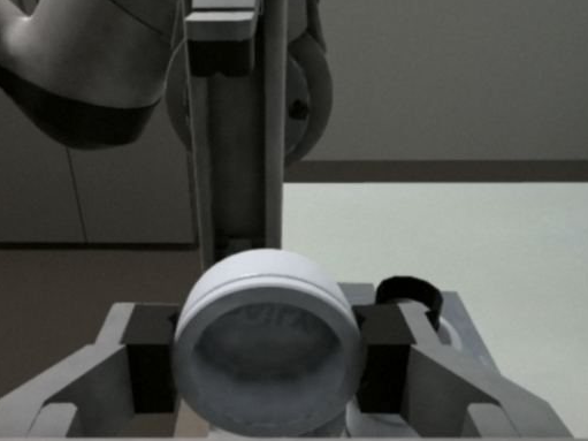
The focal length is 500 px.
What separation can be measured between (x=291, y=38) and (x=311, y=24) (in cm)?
2.0

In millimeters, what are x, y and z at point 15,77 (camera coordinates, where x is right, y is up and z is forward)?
(-177, 91, 306)

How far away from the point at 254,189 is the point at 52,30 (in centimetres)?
18.5

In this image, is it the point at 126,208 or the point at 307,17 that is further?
the point at 126,208

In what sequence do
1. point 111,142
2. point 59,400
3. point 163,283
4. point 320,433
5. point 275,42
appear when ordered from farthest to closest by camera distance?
point 163,283, point 320,433, point 111,142, point 275,42, point 59,400

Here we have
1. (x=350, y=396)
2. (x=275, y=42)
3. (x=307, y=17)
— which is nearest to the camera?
(x=350, y=396)

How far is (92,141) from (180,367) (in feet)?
0.87

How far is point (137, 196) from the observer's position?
1.92 m

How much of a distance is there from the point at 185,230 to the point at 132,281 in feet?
0.96

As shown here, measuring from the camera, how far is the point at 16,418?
0.243ft

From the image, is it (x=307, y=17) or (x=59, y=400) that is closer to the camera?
(x=59, y=400)

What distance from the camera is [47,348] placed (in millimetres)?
1535

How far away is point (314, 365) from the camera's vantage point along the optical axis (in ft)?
0.41

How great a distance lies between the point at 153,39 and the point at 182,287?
5.322ft

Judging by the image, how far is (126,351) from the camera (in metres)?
0.09

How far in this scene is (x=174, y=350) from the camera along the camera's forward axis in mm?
100

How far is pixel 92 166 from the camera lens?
1854mm

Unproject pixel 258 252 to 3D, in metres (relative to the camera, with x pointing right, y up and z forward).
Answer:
(-0.008, -0.007, 0.108)

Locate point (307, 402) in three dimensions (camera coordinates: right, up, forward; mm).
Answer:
(3, -43, 119)

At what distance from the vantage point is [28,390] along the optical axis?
8.0 centimetres

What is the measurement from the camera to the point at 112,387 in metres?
0.09

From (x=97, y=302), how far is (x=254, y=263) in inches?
71.30

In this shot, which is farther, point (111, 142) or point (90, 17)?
point (111, 142)
